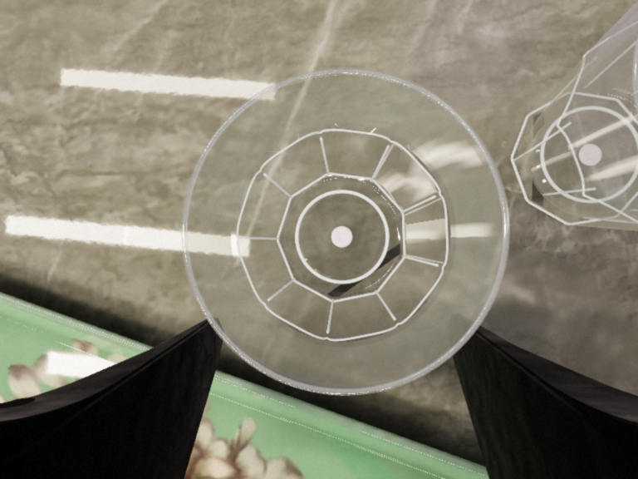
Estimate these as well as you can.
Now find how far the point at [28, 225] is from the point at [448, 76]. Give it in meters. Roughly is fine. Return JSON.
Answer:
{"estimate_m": 0.22}
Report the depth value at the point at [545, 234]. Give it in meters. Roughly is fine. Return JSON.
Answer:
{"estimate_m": 0.18}
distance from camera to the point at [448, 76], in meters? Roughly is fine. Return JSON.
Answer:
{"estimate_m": 0.18}
